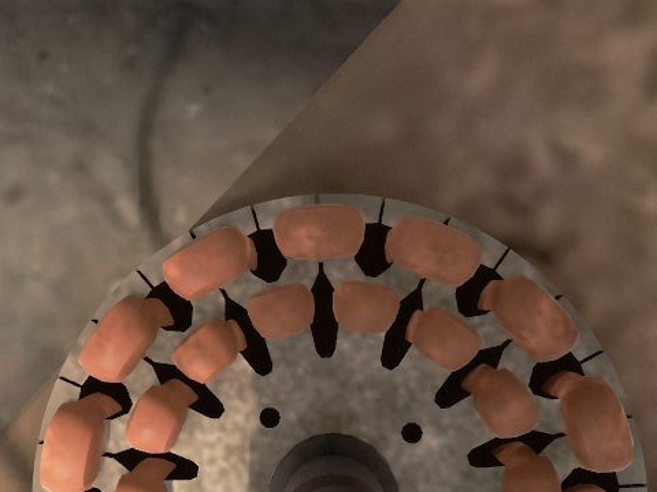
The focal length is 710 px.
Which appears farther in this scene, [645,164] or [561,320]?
[645,164]

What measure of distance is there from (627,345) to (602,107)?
53 millimetres

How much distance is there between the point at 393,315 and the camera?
14.2 cm

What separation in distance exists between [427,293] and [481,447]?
38mm

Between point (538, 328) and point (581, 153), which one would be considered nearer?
point (538, 328)

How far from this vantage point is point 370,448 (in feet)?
0.456

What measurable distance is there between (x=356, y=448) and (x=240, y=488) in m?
0.026

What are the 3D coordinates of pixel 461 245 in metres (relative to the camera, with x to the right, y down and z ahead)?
(0.026, 0.000, 0.141)

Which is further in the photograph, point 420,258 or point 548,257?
point 548,257

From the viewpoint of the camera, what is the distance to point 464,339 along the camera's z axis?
13.9 cm

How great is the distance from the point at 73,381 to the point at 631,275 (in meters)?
0.124

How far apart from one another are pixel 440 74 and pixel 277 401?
82 mm

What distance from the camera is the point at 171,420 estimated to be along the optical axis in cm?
13.8

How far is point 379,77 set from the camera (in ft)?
0.537

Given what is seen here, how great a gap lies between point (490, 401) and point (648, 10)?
3.80 inches

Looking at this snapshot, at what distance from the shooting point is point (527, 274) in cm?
14.7

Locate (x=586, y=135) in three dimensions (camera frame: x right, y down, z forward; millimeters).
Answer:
(58, -25, 162)

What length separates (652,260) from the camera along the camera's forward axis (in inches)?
6.32

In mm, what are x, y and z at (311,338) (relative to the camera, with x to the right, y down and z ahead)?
(-4, 19, 146)

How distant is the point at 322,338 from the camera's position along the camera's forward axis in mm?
158

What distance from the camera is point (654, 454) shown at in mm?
158
